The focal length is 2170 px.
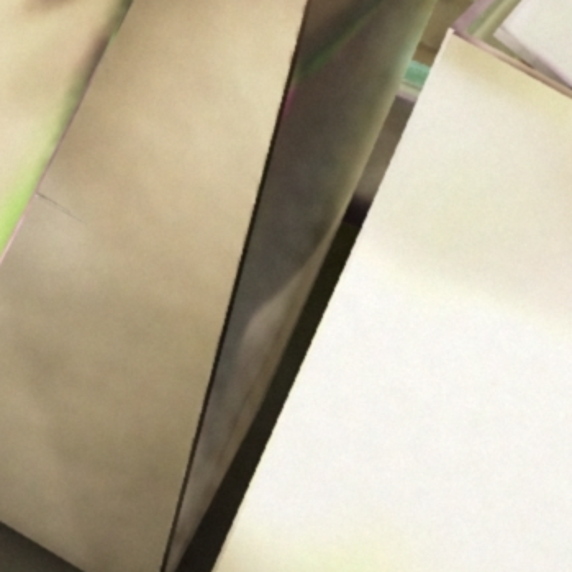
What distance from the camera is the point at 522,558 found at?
242mm

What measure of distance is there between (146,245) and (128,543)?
55 millimetres

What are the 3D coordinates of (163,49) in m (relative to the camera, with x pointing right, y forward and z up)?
(-0.015, 0.261, 0.028)

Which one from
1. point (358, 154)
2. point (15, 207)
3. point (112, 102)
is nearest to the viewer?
point (15, 207)

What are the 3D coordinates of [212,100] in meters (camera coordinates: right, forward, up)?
(-0.009, 0.260, 0.022)

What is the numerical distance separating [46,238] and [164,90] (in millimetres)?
35

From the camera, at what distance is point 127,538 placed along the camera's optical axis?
31.4 centimetres

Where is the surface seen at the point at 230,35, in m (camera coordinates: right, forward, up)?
(-0.007, 0.253, 0.029)

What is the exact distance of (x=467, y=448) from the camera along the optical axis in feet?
0.782

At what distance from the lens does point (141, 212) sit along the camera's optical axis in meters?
0.277

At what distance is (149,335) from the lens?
0.945 feet

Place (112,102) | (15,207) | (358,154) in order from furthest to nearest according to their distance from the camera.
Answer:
(358,154), (112,102), (15,207)

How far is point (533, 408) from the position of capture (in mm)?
231

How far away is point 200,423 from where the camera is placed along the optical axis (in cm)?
29.3

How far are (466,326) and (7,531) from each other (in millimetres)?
118

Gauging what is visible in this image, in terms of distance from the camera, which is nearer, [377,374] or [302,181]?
[377,374]

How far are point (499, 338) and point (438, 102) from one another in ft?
0.088

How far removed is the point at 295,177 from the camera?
269mm

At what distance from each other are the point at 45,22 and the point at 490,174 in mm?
51

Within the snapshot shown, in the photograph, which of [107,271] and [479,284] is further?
[107,271]

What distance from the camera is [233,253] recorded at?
0.271 m

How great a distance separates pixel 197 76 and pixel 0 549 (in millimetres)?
96
